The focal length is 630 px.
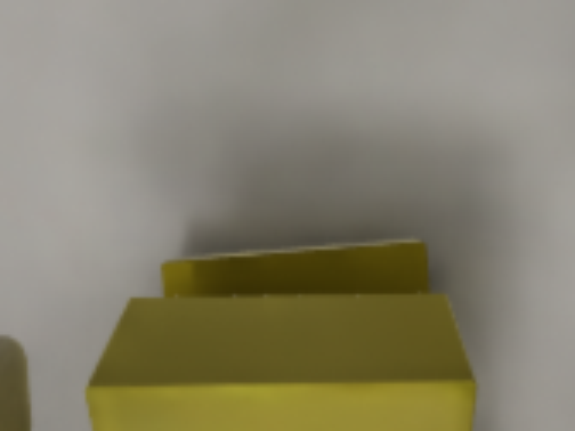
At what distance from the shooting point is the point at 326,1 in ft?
0.418

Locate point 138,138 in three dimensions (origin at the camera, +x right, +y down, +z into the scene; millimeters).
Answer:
(-30, -16, 130)

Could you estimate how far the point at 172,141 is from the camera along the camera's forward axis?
0.426 feet

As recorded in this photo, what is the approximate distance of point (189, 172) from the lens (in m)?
0.130

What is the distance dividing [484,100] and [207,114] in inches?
2.24

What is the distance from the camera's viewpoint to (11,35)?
0.430ft

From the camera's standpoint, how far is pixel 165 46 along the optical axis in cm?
12.9

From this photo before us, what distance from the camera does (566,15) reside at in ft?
0.409

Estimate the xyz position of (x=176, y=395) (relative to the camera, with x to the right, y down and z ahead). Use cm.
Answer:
(-1.4, 2.2, 8.1)

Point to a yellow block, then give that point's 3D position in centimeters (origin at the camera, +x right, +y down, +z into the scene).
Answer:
[289, 401], at (0.1, 2.3, 8.1)

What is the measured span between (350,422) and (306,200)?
0.055m

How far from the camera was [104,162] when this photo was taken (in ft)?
0.429

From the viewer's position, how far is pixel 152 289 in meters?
0.131
